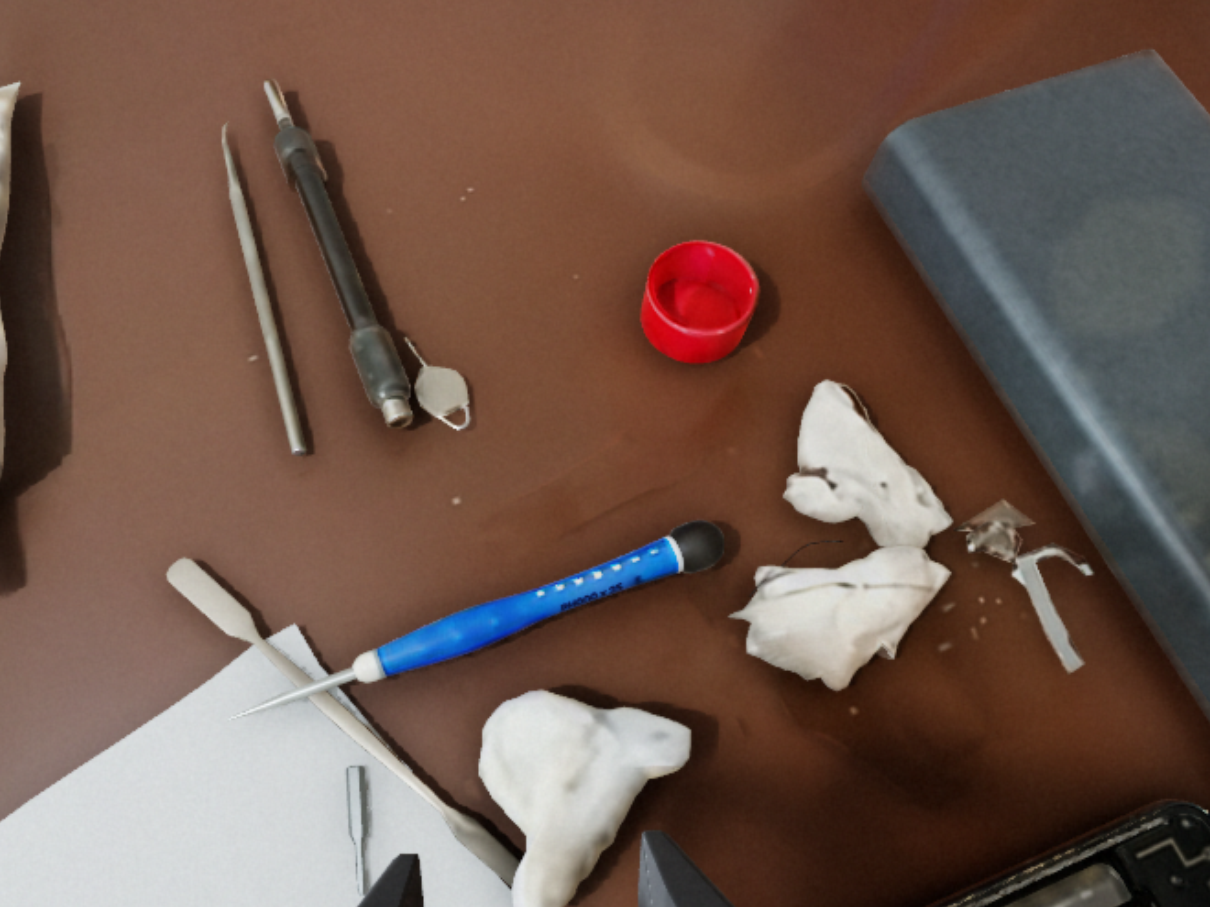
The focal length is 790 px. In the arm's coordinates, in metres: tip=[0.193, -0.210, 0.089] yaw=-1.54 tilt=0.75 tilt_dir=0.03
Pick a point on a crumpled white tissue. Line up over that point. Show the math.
Crumpled white tissue: at (571, 755)
Spot straight below the gripper: (525, 863)
Error right in the picture ≈ 0.010 m
Error up in the picture ≈ 0.022 m
Picture right, in the arm's axes = (cos(yaw), sin(yaw)) = (cos(-1.54), sin(-1.54)) = (0.031, -1.000)
Picture up, in the arm's axes = (-sin(yaw), cos(yaw)) = (1.000, 0.031)
Move = error right · picture right + error up · picture up = 0.010 · (0.031, -1.000) + 0.022 · (1.000, 0.031) = (0.022, -0.009) m
Target = tip + move = (0.193, -0.210) + (0.022, -0.009) = (0.215, -0.219) m
Distance to move = √(0.022² + (-0.009)²) = 0.024 m
Already lined up (within 0.02 m)? 0.024 ≥ 0.02, so no
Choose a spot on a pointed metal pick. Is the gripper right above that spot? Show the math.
Pointed metal pick: at (275, 352)
Spot straight below the gripper: (525, 863)
Error right in the picture ≈ -0.068 m
Error up in the picture ≈ 0.134 m
Picture right, in the arm's axes = (cos(yaw), sin(yaw)) = (cos(-1.54), sin(-1.54)) = (0.031, -1.000)
Picture up, in the arm's axes = (-sin(yaw), cos(yaw)) = (1.000, 0.031)
Move = error right · picture right + error up · picture up = -0.068 · (0.031, -1.000) + 0.134 · (1.000, 0.031) = (0.132, 0.072) m
Target = tip + move = (0.193, -0.210) + (0.132, 0.072) = (0.325, -0.138) m
Distance to move = √(0.132² + 0.072²) = 0.150 m
Lined up (within 0.02 m)? 0.150 ≥ 0.02, so no
